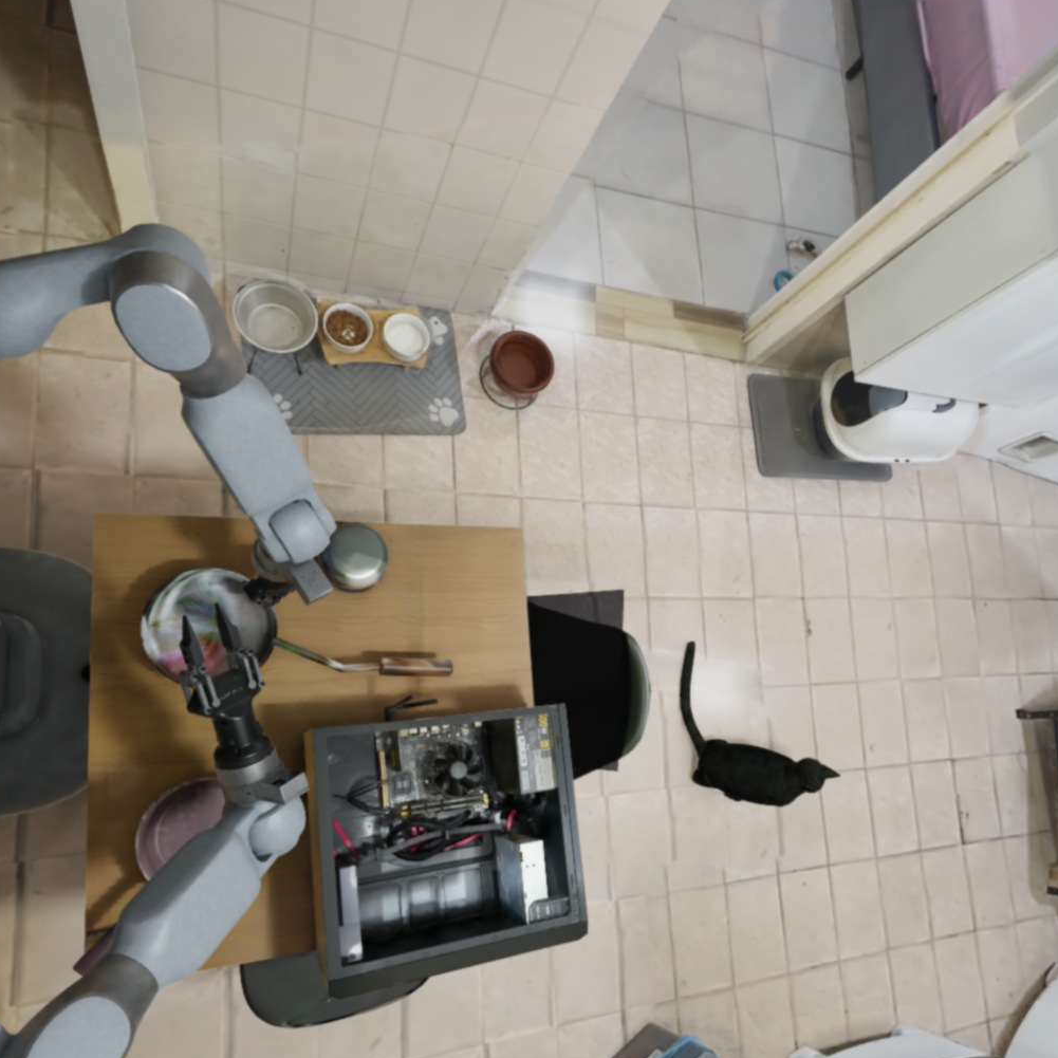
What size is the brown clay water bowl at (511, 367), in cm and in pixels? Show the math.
Actual size ≈ 19.9 cm
Opposite edges: (513, 330), (529, 395)
Size in the image = sqrt((529 - 513)^2 + (395 - 330)^2) = 67 px
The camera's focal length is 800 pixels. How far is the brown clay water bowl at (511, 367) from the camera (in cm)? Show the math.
Distance = focal length * actual size / size in the image = 800 * 19.9 / 67 = 237.6 cm
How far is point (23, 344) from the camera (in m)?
0.789
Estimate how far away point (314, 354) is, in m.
2.250
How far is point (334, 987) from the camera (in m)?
1.166
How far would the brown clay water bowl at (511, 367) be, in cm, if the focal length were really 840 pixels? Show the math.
Distance = focal length * actual size / size in the image = 840 * 19.9 / 67 = 249.5 cm
